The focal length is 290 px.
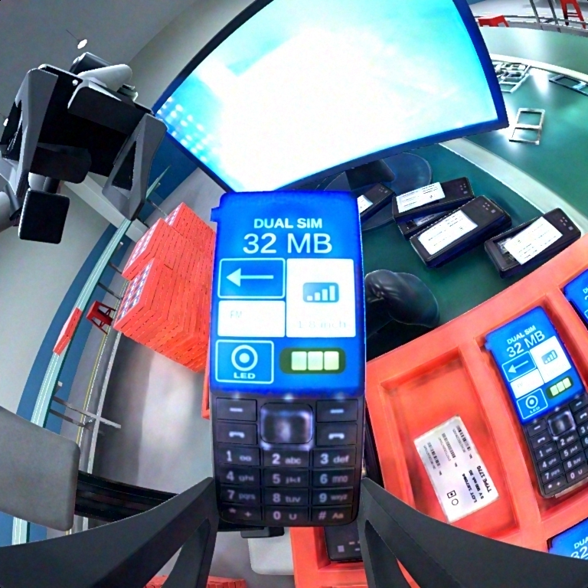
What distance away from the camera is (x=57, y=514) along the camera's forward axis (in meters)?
0.231

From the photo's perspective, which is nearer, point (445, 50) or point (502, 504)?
point (502, 504)

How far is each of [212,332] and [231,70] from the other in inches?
14.39

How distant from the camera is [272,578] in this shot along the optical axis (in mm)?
756

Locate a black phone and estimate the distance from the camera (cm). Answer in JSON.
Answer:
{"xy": [292, 384], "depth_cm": 8.0}

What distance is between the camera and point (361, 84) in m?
0.267

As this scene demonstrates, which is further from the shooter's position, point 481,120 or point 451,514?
point 481,120

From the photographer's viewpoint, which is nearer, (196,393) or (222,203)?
(222,203)

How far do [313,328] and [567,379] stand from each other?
0.158m

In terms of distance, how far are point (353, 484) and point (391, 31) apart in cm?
36.3

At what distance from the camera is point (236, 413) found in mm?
78

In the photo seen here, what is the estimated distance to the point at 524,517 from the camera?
80 mm

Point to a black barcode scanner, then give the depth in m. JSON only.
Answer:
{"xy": [400, 302], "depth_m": 0.238}

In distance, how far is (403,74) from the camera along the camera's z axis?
0.782 feet

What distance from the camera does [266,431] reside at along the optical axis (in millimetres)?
77

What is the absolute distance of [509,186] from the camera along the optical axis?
11.05 inches

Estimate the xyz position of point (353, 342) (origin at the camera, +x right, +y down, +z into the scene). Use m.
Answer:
(0.017, 0.014, 0.082)

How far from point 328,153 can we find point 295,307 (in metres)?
0.362

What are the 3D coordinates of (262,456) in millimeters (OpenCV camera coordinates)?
(-9, 49, 76)
